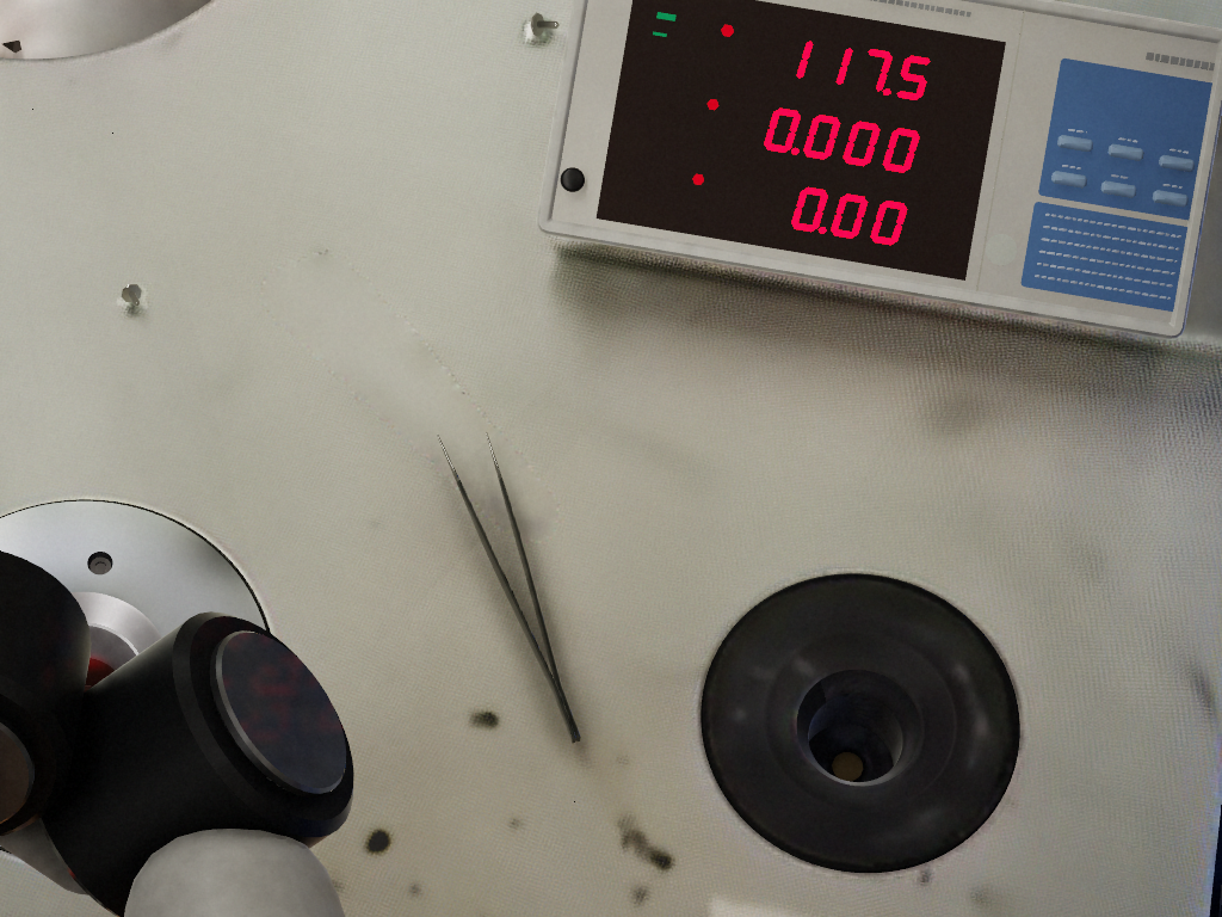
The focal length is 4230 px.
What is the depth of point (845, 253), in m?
1.34
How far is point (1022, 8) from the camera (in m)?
1.33
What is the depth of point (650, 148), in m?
1.34
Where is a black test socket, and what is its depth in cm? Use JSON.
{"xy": [889, 769], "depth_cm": 135.1}
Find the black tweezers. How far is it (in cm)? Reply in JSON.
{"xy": [562, 701], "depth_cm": 130.4}
